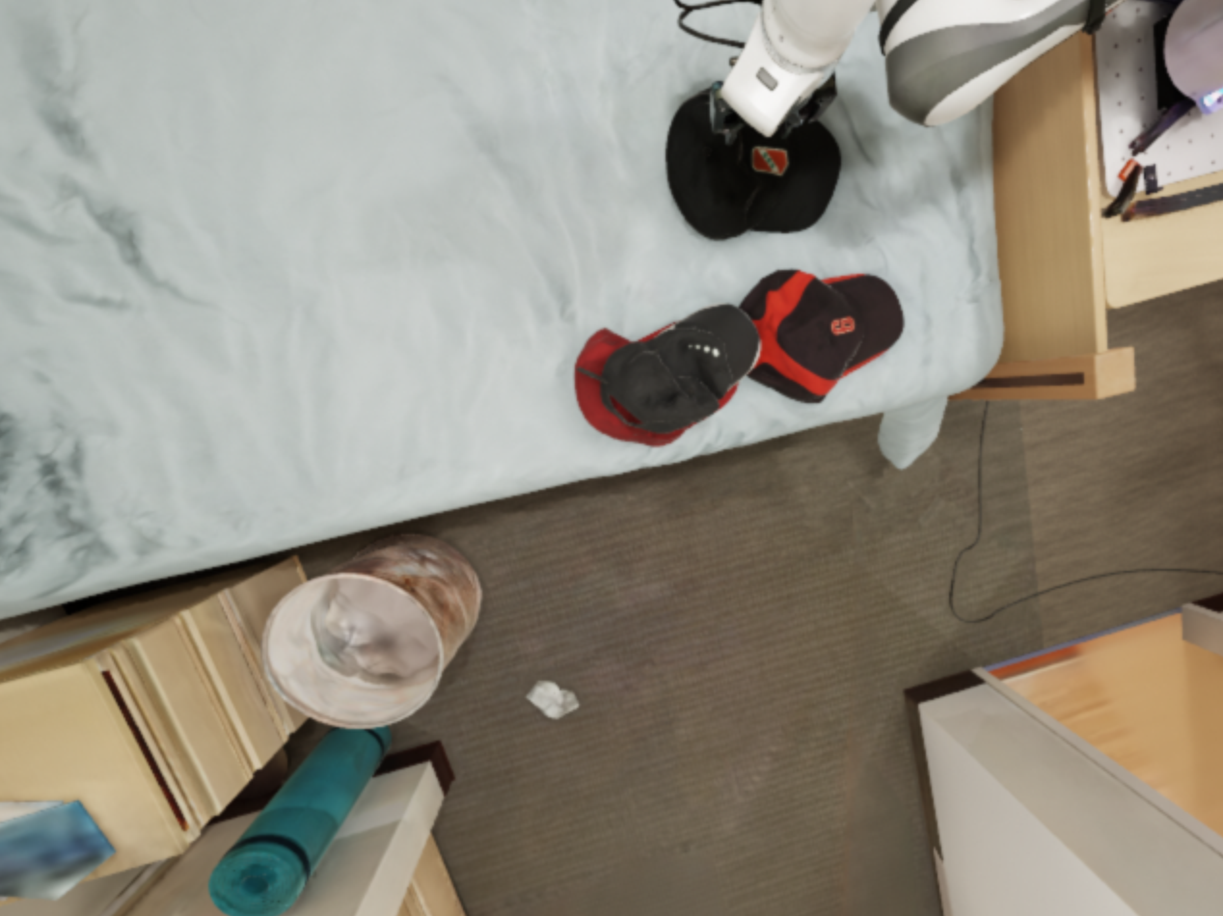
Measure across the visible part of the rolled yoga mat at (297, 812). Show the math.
True span ≈ 17.9 cm
Edge pixels: (275, 794), (331, 841)
Apparent span = √((331 - 275)² + (841 - 794)²) = 73 px
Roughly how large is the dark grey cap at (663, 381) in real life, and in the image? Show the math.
True span ≈ 26.7 cm
Edge pixels: (607, 409), (759, 336)
Apparent span = √((759 - 607)² + (409 - 336)²) = 169 px
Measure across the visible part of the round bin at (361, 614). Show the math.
True span ≈ 39.0 cm
Edge pixels: (336, 565), (419, 707)
Apparent span = √((419 - 336)² + (707 - 565)²) = 164 px
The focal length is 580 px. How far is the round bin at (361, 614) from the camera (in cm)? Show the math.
Depth = focal length × true span / apparent span = 580 × 39.0 / 164 = 137.9 cm
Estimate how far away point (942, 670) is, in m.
2.05
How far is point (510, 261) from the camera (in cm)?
86.3
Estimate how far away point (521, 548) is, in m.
1.75
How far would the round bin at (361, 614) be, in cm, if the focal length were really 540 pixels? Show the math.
Depth = focal length × true span / apparent span = 540 × 39.0 / 164 = 128.4 cm
